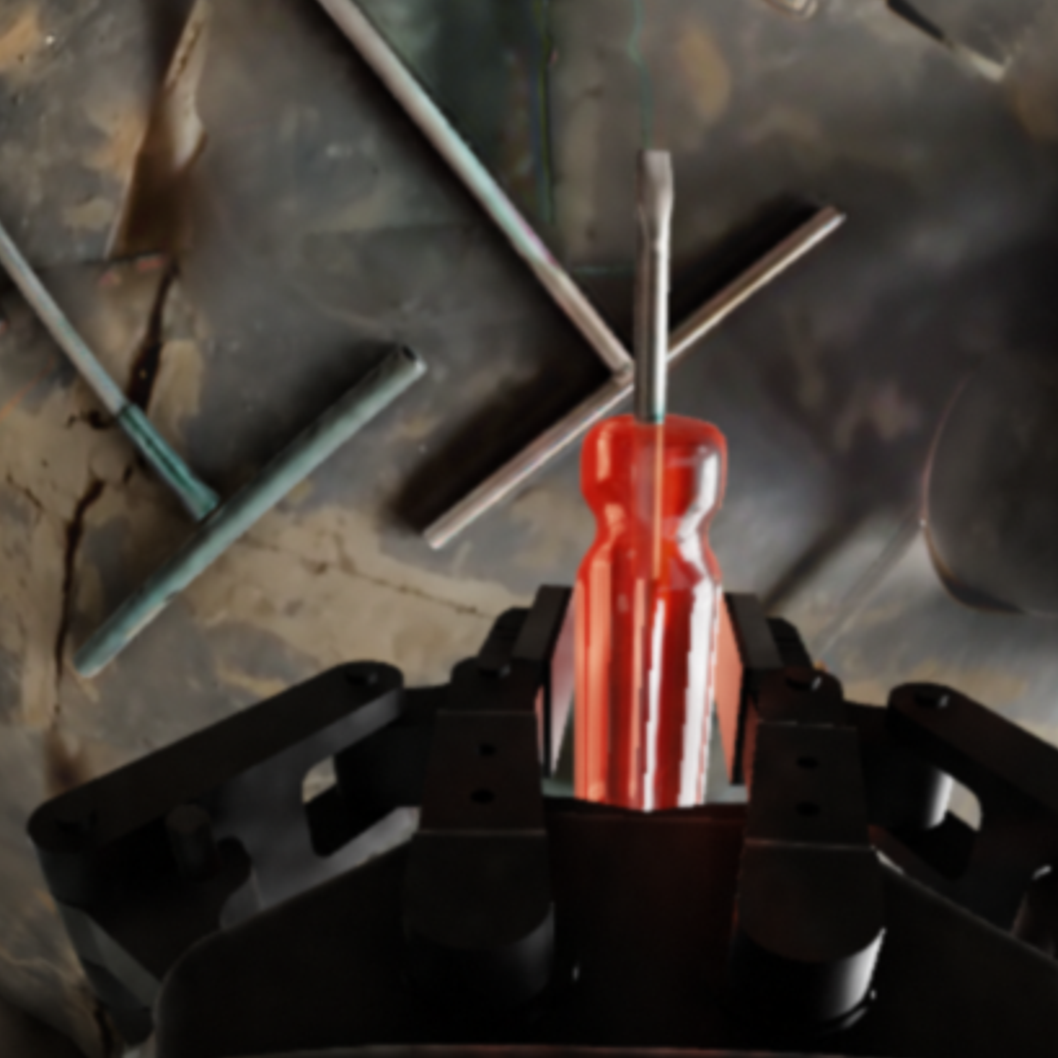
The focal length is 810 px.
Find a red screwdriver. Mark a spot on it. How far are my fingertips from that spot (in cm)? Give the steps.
Where the fingertips would meet: pixel (646, 648), depth ~ 15.1 cm
Red screwdriver: pixel (647, 497), depth ~ 13.7 cm
Ahead = object depth - fingertip depth = 13.7 - 15.1 = -1.4 cm
Right of the fingertips ~ 0.0 cm
Down from the fingertips ~ -3.0 cm
Straight-line distance = sqrt(ahead**2 + right**2 + down**2) = sqrt((-1.4)**2 + 0.0**2 + (-3.0)**2) = 3.3 cm
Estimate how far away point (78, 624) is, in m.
0.27
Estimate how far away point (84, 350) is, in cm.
24.0
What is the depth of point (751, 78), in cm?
26.8
